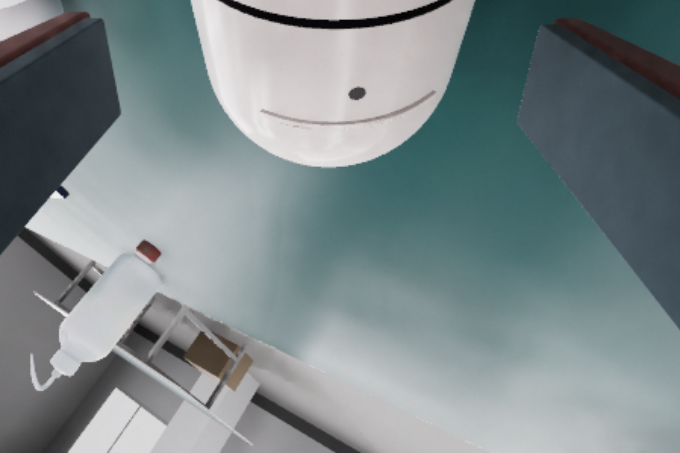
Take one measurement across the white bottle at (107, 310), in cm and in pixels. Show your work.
Physical span ≈ 7.1 cm
Edges: (86, 293), (128, 327)
Apparent span = √((128 - 86)² + (327 - 293)²) = 54 px
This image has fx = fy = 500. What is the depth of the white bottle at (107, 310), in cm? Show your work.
Distance = focal length × physical span / apparent span = 500 × 7.1 / 54 = 65.7 cm
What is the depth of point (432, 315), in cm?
31.2
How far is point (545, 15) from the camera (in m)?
0.132
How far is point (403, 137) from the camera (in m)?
0.122
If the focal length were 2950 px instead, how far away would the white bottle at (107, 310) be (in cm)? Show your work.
Distance = focal length × physical span / apparent span = 2950 × 7.1 / 54 = 387.9 cm
